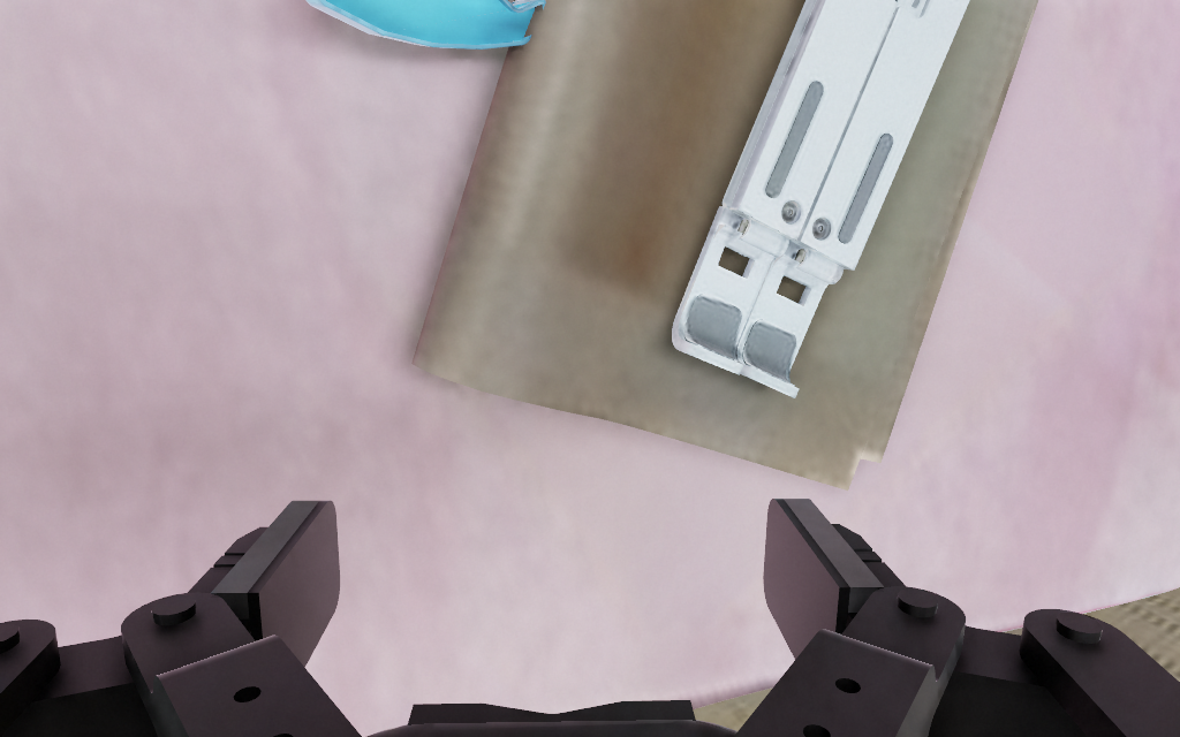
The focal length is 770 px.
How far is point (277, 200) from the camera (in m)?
0.25
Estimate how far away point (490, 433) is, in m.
0.30
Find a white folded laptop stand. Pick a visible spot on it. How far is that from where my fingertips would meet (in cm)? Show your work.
Where the fingertips would meet: pixel (554, 536), depth ≈ 15.2 cm
White folded laptop stand: pixel (814, 200), depth ≈ 29.9 cm
Ahead = object depth - fingertip depth = 29.9 - 15.2 = 14.7 cm
Right of the fingertips ≈ 9.4 cm
Down from the fingertips ≈ -9.8 cm
Distance = √(ahead² + right² + down²) = √(14.7² + 9.4² + (-9.8)²) = 20.0 cm
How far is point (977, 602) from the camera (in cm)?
40.6
